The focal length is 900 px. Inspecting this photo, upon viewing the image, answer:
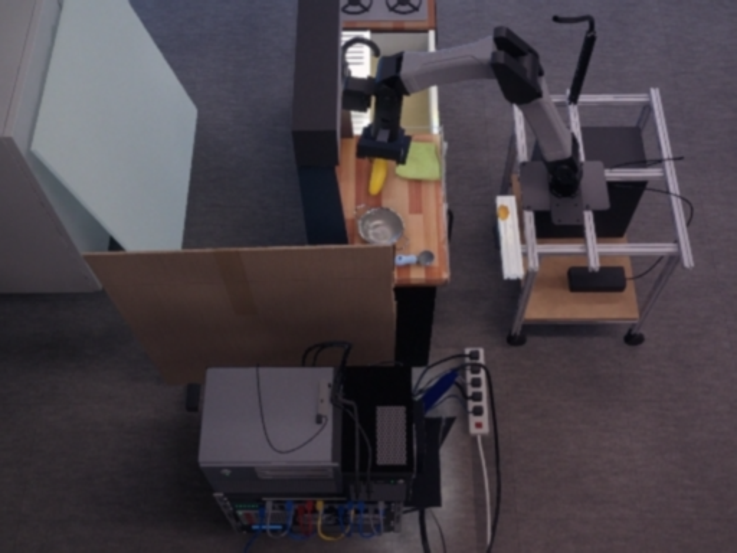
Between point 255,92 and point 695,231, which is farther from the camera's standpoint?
point 255,92

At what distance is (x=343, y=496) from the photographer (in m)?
1.86

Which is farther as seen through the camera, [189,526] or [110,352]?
[110,352]

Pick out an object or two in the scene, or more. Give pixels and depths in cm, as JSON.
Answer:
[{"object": "yellow banana", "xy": [377, 166], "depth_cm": 199.0}, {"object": "silver metal bowl", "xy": [373, 231], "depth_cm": 194.3}]

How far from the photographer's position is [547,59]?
2.86 m

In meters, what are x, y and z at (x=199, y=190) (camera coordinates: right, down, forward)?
(-0.494, -0.250, 2.634)

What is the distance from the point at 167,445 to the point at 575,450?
101.8cm

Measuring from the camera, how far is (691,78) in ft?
9.23

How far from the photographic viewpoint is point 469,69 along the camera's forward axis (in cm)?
167.3

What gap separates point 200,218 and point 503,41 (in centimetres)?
121.1

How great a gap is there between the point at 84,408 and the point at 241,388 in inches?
29.21

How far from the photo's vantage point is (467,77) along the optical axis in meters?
1.69

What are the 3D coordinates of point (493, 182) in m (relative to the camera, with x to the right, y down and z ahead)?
(0.364, -0.276, 2.635)

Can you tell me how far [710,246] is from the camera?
2.52m

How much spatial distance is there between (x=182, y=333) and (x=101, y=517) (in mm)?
542

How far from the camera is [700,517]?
7.081 feet

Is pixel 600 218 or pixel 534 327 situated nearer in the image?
pixel 600 218

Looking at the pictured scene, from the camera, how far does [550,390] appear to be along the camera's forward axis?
2.32 m
